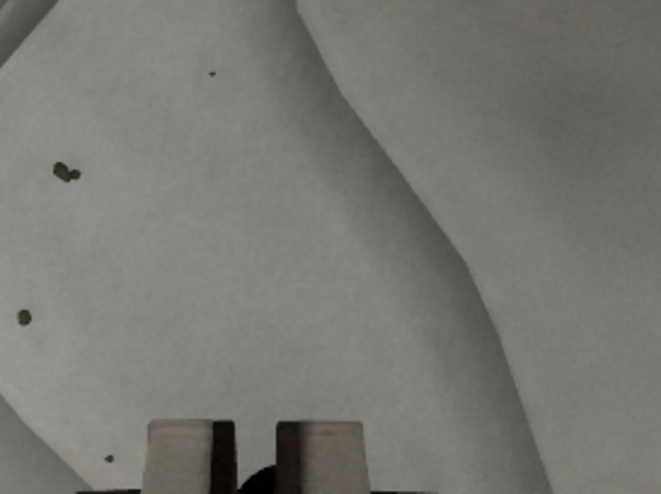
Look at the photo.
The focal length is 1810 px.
- real distance the surface at 337,274 to the surface at 550,286: 3 centimetres
- deeper of the surface at 553,119 and the surface at 337,274: The surface at 337,274
- the surface at 332,88 ↔ the surface at 621,134 distance: 4 centimetres
- measured depth of the surface at 621,134: 18 centimetres
- distance between the surface at 262,134 and the surface at 553,119: 4 centimetres
- estimated depth of the surface at 550,286: 19 centimetres
- distance from camera to the surface at 262,134: 20 centimetres
- the surface at 54,66 range from camera: 19 centimetres
